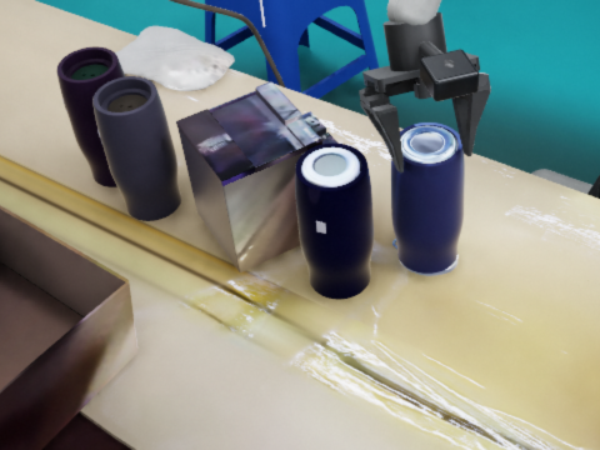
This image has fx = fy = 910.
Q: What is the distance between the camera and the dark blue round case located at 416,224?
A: The range from the camera to the dark blue round case located at 416,224 is 0.97 m.
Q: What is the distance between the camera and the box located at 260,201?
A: The range from the camera to the box located at 260,201 is 1.01 m.
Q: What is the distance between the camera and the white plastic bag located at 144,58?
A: The range from the camera to the white plastic bag located at 144,58 is 1.36 m.
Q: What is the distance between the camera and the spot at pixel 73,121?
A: The range from the camera to the spot at pixel 73,121 is 1.12 m.
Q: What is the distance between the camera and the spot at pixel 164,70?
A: The range from the camera to the spot at pixel 164,70 is 1.34 m.
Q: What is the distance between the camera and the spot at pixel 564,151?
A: The range from the camera to the spot at pixel 564,151 is 2.26 m.
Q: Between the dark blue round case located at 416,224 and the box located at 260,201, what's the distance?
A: The segment joining the dark blue round case located at 416,224 and the box located at 260,201 has a length of 0.17 m.
